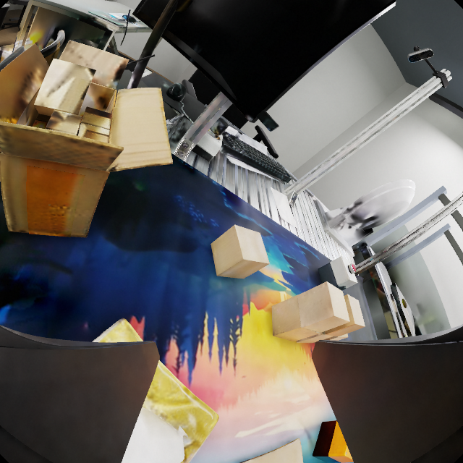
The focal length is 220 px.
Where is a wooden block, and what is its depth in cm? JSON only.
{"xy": [231, 249], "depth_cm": 31.7}
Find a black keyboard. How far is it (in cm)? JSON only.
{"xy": [238, 145], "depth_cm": 60.2}
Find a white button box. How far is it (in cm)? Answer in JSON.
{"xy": [341, 266], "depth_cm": 53.8}
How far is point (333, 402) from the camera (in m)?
0.06
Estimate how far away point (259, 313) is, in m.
0.35
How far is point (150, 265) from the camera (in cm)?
26.3
